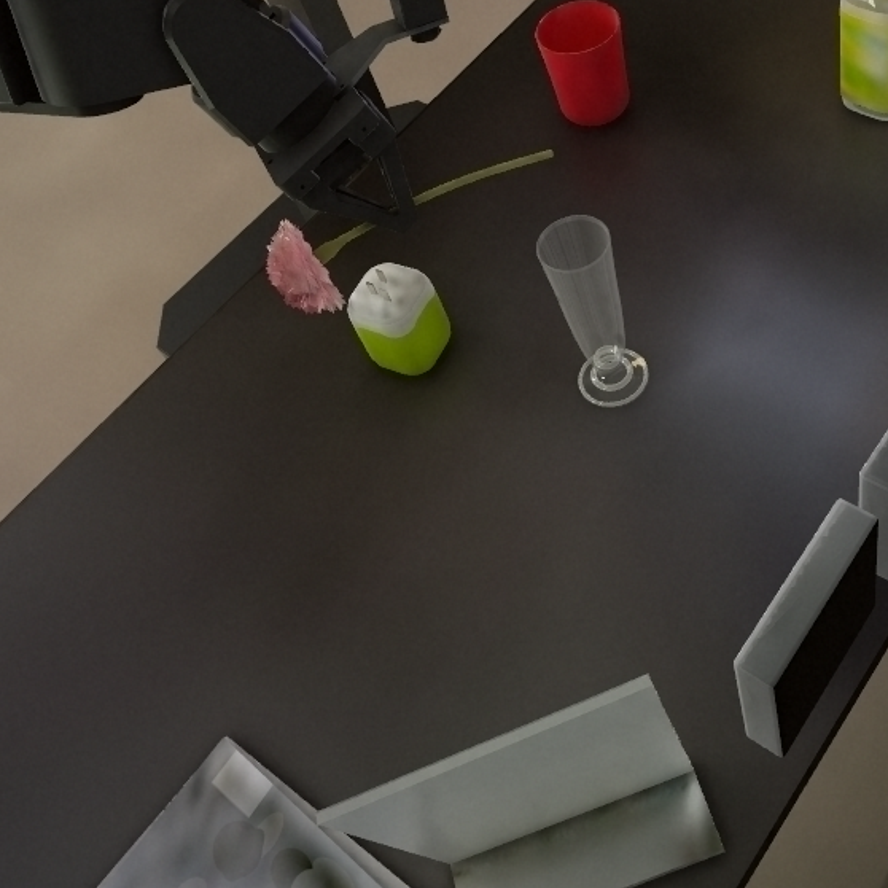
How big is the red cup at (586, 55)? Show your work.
Physical size ≈ 10.8 cm
Endpoints: (569, 3), (609, 122)
Size in the image = sqrt((609 - 569)^2 + (122 - 3)^2) = 126 px
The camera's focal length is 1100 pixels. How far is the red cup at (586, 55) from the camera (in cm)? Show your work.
Depth = focal length * physical size / size in the image = 1100 * 10.8 / 126 = 94.3 cm
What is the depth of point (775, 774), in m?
0.62
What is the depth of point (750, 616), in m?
0.68
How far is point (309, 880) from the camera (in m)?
0.63
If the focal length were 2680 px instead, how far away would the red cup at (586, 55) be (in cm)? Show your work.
Depth = focal length * physical size / size in the image = 2680 * 10.8 / 126 = 229.7 cm
